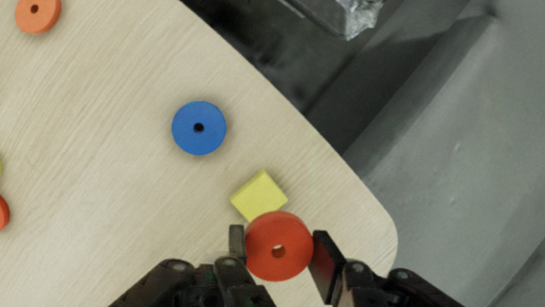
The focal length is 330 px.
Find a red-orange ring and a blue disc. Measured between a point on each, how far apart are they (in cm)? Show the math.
Red-orange ring: at (290, 232), depth ≈ 15.8 cm
Blue disc: at (192, 112), depth ≈ 21.4 cm
Difference in the image plane ≈ 9.1 cm
Depth difference = 21.4 - 15.8 = 5.6 cm
Total distance = sqrt(difference in the image plane^2 + depth difference^2) = sqrt(9.1^2 + 5.6^2) = 10.7 cm
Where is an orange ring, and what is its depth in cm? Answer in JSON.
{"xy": [29, 19], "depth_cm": 18.7}
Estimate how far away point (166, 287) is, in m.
0.10
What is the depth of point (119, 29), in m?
0.20
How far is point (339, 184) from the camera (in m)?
0.24
